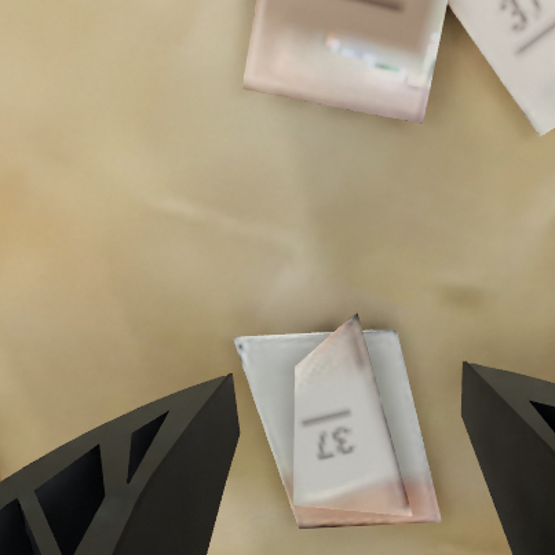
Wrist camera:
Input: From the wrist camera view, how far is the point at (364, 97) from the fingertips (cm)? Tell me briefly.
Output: Close to 6.1cm.
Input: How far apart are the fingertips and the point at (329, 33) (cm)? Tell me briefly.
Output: It measures 7.0cm.
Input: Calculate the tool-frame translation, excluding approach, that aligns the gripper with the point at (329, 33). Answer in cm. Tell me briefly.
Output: Move 0.2cm left and 5.9cm up.
